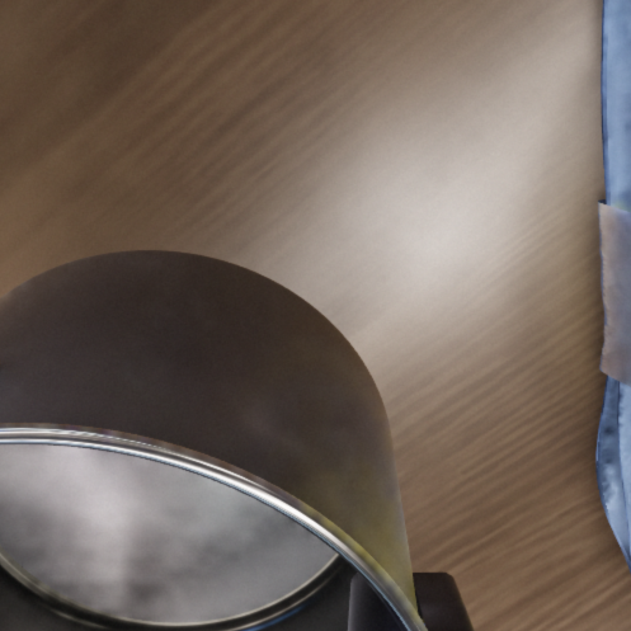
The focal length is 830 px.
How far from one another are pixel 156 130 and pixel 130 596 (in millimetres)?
105

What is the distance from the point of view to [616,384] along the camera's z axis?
0.222 m

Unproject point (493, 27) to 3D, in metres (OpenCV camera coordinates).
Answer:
(0.042, -0.068, 0.189)

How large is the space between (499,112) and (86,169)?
0.335 feet

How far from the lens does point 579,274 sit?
21.4cm

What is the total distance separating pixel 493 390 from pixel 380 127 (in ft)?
0.259

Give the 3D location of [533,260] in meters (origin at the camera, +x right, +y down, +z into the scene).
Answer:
(0.057, -0.014, 0.213)

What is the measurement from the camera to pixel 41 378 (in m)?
0.104

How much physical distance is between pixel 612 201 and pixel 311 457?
0.129 meters

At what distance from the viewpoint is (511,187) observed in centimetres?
20.5

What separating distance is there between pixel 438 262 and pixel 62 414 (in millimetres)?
134

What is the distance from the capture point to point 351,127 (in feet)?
0.654

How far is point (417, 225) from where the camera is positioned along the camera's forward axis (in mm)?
209

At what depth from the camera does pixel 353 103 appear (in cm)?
19.7

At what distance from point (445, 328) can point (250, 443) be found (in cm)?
12.7

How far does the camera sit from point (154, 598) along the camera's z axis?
0.182 m

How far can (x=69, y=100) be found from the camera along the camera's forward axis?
0.198 m

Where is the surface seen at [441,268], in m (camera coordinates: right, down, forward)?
(0.033, -0.012, 0.214)
